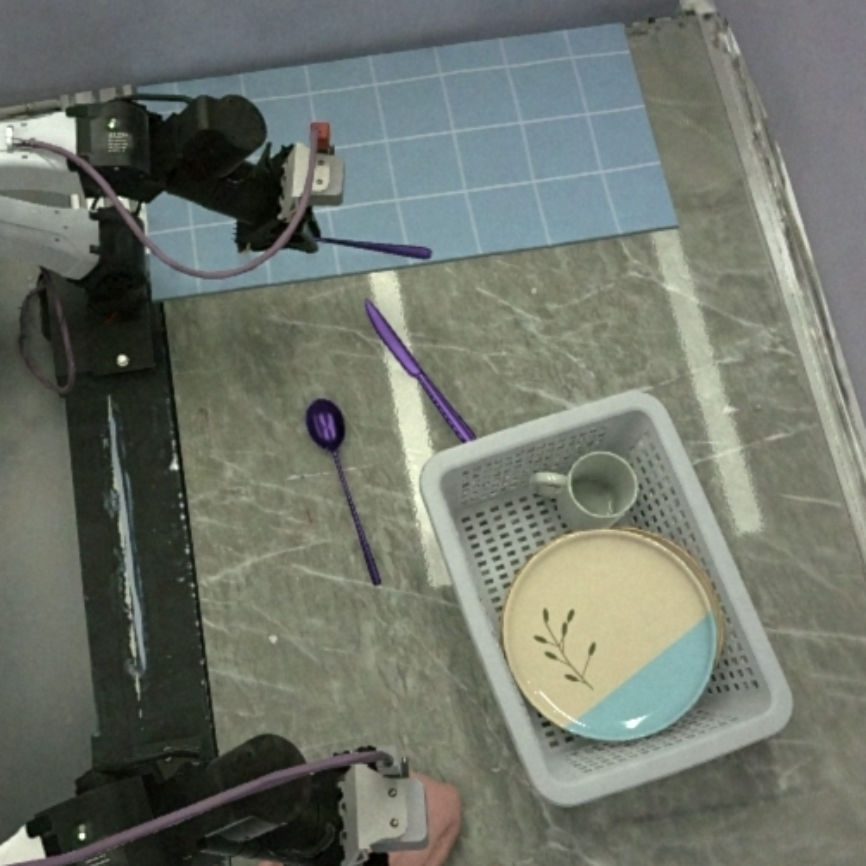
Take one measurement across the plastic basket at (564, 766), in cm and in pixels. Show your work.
Physical span: about 36.2 cm
Opposite edges: (533, 420), (674, 773)
Span in the image = sqrt((674 - 533)^2 + (773 - 420)^2) = 380 px
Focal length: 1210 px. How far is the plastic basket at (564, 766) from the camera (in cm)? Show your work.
Depth = focal length * physical span / span in the image = 1210 * 36.2 / 380 = 115.3 cm
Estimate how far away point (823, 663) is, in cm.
126.5
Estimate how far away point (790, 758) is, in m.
1.236
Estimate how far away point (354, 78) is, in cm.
151.4
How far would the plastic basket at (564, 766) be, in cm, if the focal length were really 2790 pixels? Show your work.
Depth = focal length * physical span / span in the image = 2790 * 36.2 / 380 = 265.8 cm
